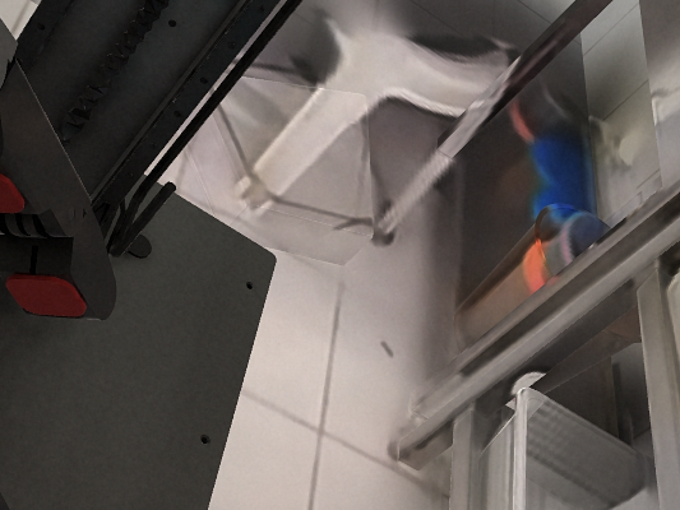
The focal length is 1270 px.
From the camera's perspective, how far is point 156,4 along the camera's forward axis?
0.92m

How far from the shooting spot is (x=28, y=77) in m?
1.02

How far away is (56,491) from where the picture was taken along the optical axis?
0.97 m

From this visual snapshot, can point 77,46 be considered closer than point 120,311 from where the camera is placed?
Yes

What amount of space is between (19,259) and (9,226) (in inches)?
0.76

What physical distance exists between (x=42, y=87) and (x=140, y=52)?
0.311ft

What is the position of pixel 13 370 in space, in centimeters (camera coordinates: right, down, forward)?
(-26.2, 9.2, 101.6)

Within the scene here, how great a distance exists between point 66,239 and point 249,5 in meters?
0.38

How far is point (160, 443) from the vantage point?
106.0cm

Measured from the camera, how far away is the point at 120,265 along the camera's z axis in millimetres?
1152

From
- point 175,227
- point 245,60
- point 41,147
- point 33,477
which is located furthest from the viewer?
point 175,227

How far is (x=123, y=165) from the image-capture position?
1.03 m

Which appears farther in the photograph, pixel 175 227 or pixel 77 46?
pixel 175 227

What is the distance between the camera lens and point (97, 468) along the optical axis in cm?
100.8

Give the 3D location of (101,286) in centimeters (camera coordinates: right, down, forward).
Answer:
(-11.2, 1.5, 59.6)

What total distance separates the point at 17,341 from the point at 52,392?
2.05 inches

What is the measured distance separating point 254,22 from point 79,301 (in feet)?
1.27

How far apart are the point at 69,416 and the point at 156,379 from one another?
0.324 ft

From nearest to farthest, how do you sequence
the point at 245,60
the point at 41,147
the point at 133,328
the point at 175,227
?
the point at 41,147 < the point at 245,60 < the point at 133,328 < the point at 175,227

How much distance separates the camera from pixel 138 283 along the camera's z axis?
3.778 ft

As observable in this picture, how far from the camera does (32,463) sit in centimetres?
97.6

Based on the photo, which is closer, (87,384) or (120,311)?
(87,384)

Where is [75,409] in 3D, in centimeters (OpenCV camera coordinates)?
(-21.4, 12.6, 102.9)
